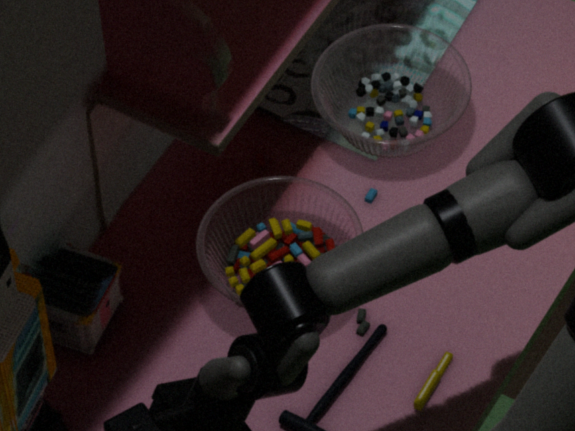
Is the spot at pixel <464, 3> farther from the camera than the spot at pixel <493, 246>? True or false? True
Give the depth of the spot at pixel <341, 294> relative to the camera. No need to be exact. About 2.1 m
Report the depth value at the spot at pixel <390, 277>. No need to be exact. About 2.1 m
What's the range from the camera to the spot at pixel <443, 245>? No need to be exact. About 2.1 m
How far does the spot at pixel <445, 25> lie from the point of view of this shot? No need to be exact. About 2.7 m
